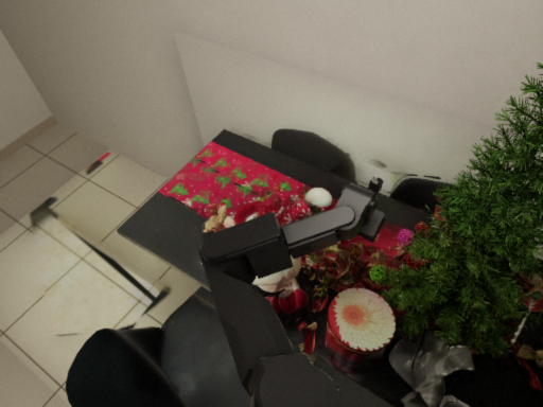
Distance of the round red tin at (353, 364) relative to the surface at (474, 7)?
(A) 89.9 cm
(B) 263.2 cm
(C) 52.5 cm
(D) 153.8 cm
(A)
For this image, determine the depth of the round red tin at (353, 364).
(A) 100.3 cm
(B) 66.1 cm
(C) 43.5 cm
(A)
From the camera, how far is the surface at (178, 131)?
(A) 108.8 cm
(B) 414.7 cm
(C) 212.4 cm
(C)
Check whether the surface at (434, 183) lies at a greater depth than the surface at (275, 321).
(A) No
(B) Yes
(B)
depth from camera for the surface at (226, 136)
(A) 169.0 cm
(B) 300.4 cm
(A)
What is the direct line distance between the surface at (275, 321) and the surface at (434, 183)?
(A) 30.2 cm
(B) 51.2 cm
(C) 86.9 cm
(C)
